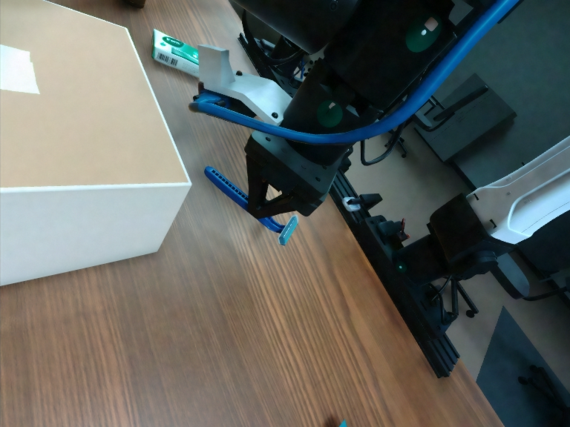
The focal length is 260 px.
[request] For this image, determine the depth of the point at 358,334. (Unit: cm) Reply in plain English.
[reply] That's 33.2 cm.
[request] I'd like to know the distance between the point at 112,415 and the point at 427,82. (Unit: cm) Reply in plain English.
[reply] It comes to 26.1 cm.
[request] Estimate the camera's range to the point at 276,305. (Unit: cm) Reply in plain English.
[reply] It's 28.7 cm away.
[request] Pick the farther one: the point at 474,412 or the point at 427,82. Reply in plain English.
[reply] My answer is the point at 474,412.
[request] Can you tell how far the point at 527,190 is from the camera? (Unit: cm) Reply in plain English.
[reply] Around 26.7 cm.
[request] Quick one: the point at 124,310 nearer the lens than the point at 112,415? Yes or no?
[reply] no
